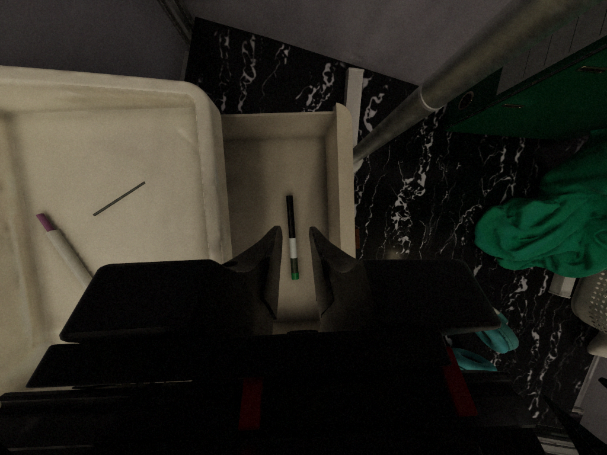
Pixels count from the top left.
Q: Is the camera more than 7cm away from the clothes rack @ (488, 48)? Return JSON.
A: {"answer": true}
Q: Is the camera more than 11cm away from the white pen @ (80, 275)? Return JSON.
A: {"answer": true}
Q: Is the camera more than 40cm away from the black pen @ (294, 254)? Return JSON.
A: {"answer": false}
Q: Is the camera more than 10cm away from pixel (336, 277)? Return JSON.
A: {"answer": false}
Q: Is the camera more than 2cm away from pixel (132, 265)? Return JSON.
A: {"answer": true}
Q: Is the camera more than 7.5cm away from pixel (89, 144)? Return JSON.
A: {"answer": true}
